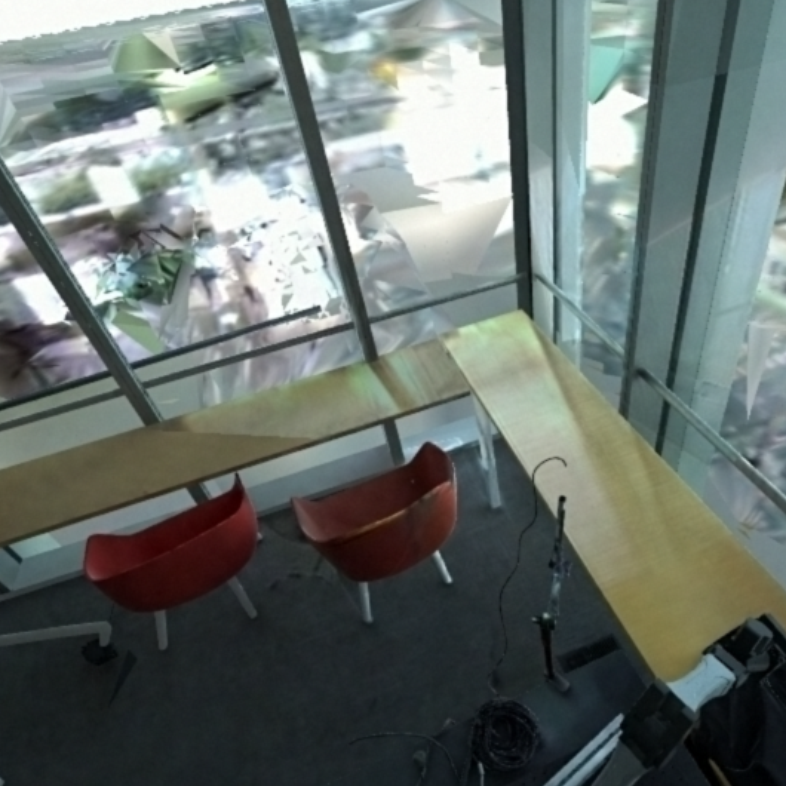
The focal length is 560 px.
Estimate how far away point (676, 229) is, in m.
1.726
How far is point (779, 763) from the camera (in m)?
1.199
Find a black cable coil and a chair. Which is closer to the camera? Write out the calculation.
Black cable coil: pixel (522, 720), depth ≈ 127.8 cm
Chair: pixel (184, 564), depth ≈ 190.4 cm
Depths: 127.8 < 190.4
Closer to the camera: black cable coil
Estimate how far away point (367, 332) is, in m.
2.486
